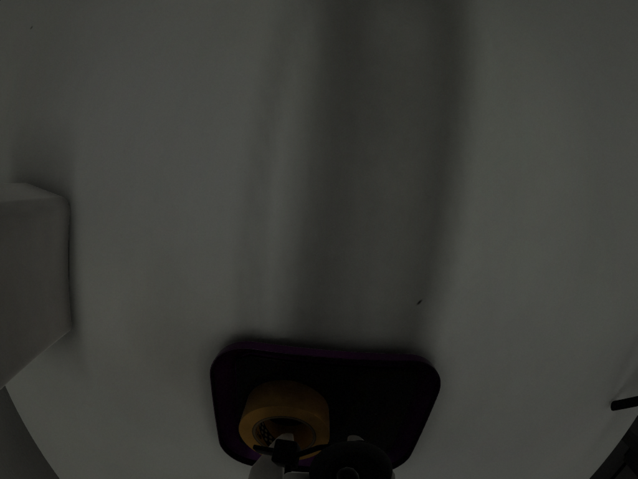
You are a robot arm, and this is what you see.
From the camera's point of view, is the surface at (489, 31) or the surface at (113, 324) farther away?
The surface at (113, 324), I'd say.
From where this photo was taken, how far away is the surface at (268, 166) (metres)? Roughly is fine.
Maybe 0.11 metres.
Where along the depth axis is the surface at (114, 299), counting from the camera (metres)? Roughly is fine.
It's roughly 0.12 metres from the lens.
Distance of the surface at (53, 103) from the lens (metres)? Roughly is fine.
That's 0.10 metres.
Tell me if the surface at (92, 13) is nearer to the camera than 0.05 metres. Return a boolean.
False
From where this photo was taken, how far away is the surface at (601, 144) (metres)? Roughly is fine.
That's 0.10 metres.
